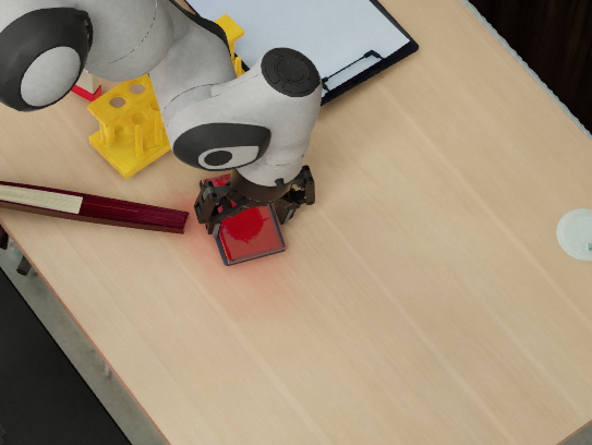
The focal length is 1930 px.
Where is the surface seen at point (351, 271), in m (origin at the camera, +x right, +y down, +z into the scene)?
(0.070, 0.061, 2.417)

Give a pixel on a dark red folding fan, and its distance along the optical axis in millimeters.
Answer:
[25,200], 2418 millimeters

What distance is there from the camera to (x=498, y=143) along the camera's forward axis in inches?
99.19

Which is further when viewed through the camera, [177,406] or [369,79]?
[369,79]

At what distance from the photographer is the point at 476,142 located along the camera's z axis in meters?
2.519

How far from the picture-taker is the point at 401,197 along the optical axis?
8.112 ft

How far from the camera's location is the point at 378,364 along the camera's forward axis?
2355 mm

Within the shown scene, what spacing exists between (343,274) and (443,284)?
12.5 cm

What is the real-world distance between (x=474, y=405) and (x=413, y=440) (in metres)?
0.089

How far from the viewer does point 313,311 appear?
7.831 ft

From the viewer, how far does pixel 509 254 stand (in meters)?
2.438

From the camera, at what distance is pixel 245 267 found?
94.99 inches

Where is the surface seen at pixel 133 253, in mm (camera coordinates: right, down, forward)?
(-203, 39, 2416)

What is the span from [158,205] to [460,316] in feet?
1.336

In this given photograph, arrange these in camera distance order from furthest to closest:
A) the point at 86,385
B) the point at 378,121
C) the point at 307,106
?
the point at 86,385 > the point at 378,121 > the point at 307,106

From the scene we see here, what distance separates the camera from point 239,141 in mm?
2154

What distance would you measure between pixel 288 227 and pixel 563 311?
0.360m

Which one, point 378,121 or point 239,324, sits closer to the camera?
point 239,324
